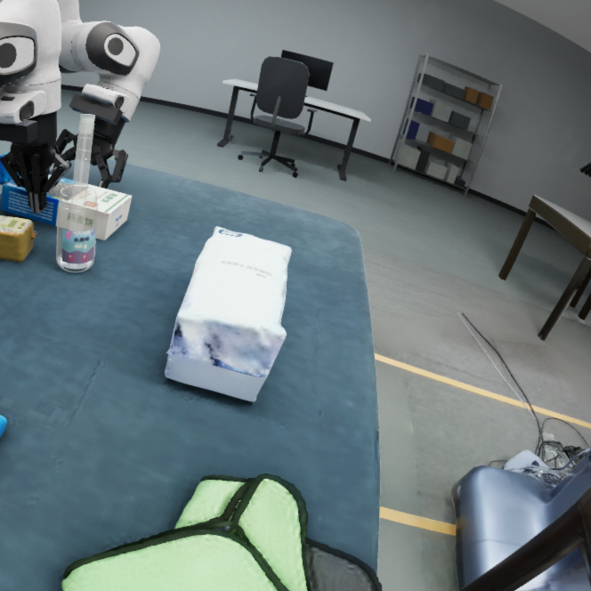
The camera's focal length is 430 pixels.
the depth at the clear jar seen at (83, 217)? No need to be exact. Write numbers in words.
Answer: Fifty centimetres.
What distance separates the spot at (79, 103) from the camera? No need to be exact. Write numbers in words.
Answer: Sixty-two centimetres.
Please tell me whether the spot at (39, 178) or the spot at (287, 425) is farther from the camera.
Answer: The spot at (39, 178).
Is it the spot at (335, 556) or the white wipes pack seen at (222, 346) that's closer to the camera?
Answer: The spot at (335, 556).
